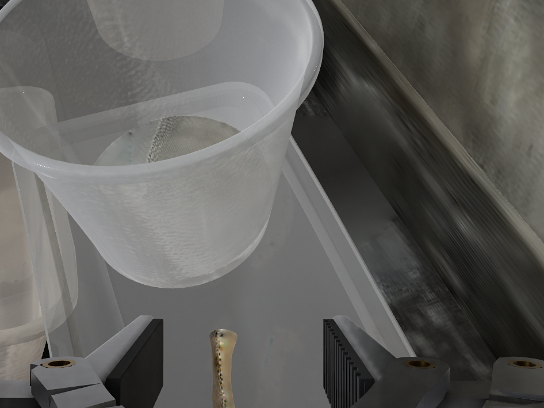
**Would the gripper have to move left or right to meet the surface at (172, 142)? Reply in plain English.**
Pretty sure it's left.

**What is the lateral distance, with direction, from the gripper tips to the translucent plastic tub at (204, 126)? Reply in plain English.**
Maybe 1.8 centimeters left.

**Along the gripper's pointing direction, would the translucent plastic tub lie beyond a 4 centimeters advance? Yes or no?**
yes

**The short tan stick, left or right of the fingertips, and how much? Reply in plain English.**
It comes to 0.8 centimeters left.

